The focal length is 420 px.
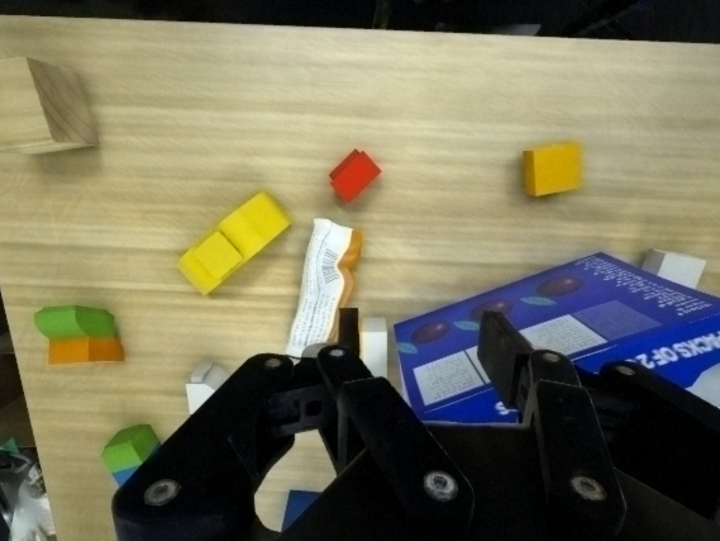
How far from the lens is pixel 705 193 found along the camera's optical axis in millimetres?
327

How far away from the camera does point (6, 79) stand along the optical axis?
0.259 meters

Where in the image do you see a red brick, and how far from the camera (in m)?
(362,166), 0.291 m

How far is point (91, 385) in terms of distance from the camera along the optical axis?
14.61 inches

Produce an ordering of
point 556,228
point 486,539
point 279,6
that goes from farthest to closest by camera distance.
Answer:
1. point 279,6
2. point 556,228
3. point 486,539

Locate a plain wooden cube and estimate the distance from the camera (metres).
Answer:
(44,105), 0.266 metres

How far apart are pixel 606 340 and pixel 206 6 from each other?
120.0 centimetres

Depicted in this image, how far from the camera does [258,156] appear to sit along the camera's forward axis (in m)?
0.320

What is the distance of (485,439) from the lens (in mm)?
90

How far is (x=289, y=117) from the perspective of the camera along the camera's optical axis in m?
0.313

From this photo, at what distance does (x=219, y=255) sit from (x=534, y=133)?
0.247 meters

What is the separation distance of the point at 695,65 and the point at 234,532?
0.397 m

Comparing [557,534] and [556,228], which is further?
[556,228]

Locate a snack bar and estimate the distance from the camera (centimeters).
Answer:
(335,289), 33.4 centimeters

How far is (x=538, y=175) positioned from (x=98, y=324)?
1.169 ft

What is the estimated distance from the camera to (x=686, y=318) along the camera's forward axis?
21.4 centimetres

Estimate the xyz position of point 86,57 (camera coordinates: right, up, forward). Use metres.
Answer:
(-0.196, 0.152, 0.303)

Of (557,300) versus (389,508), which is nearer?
(389,508)

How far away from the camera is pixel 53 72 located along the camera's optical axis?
0.913 ft

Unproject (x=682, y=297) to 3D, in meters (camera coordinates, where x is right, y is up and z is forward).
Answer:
(0.181, -0.015, 0.236)
